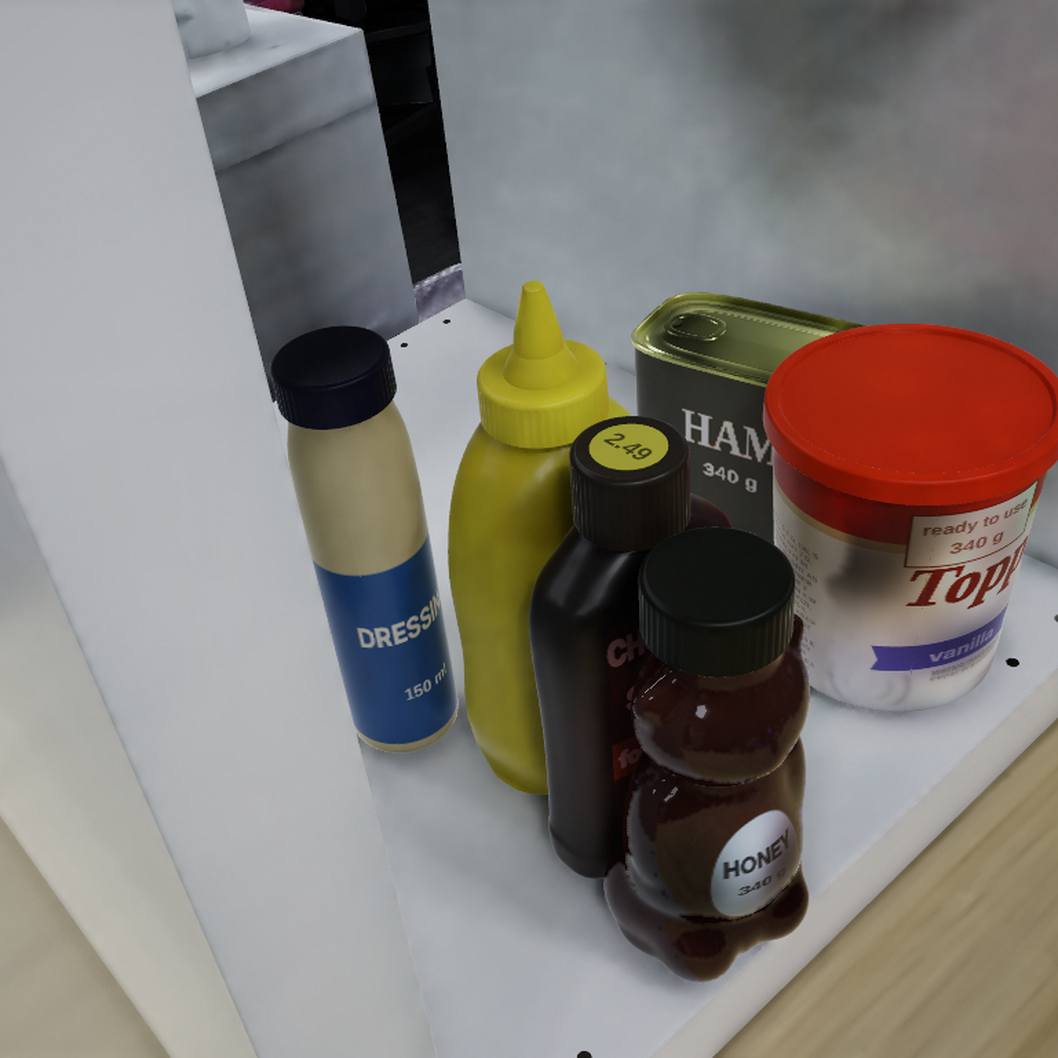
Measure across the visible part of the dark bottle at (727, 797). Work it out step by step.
Actual size ≈ 5.3 cm
Edges: (625, 797), (804, 798)
Size in pixels = √((804 - 625)² + (798 - 797)²) = 179 px
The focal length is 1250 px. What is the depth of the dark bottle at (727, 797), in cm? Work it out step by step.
Distance from the camera = focal length × actual size / size in pixels = 1250 × 5.3 / 179 = 37.0 cm
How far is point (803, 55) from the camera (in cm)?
47.5
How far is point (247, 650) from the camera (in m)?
0.190
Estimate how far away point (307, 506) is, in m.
0.403
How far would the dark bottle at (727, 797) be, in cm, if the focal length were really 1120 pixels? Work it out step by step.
Distance from the camera = focal length × actual size / size in pixels = 1120 × 5.3 / 179 = 33.2 cm
